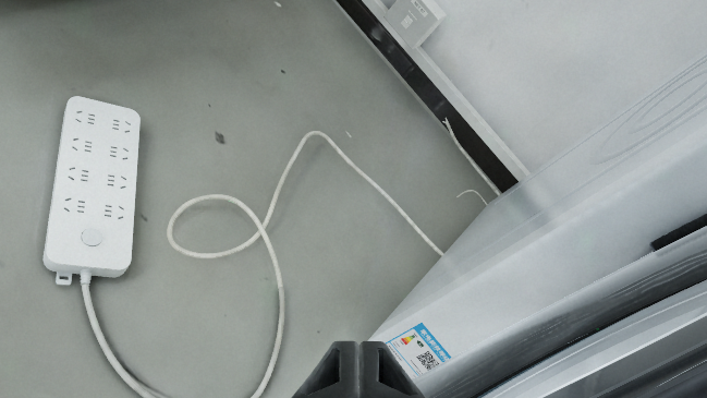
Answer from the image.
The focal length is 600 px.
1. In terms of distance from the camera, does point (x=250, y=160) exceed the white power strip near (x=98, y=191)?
yes
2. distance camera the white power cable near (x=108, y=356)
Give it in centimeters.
63.9
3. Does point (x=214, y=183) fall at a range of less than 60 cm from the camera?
no
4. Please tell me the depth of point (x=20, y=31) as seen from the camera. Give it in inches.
31.2
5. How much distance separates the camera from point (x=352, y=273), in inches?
35.1
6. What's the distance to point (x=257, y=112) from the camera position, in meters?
0.950
